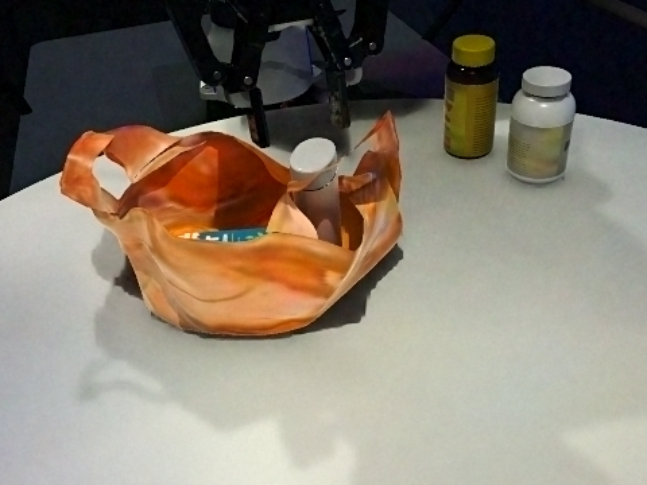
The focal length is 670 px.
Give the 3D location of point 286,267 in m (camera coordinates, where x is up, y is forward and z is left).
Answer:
(-0.016, 0.439, 0.024)

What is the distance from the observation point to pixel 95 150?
52.3cm

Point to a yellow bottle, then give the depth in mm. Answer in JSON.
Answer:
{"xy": [479, 107], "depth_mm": 625}

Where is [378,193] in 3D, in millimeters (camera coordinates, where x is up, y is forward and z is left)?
(35, 477, -39)

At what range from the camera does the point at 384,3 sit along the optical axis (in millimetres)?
419

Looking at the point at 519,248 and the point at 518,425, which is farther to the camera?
the point at 519,248

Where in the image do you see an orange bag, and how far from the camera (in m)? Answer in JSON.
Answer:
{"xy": [235, 177], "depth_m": 0.605}

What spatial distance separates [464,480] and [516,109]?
0.339m

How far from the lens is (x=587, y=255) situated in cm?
53.3

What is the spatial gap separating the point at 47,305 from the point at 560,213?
433 millimetres

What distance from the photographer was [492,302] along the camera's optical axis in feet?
1.635

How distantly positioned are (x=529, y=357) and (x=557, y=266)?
0.342ft

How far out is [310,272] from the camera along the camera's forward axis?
44.2 centimetres

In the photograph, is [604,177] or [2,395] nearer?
[2,395]

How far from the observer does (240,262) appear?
429 millimetres

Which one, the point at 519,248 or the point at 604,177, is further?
the point at 604,177

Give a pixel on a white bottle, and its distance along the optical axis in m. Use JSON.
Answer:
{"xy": [533, 160], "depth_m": 0.601}

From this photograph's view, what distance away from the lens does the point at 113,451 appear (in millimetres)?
421

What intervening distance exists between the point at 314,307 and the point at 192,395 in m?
0.100

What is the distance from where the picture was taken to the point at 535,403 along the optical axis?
1.385 feet
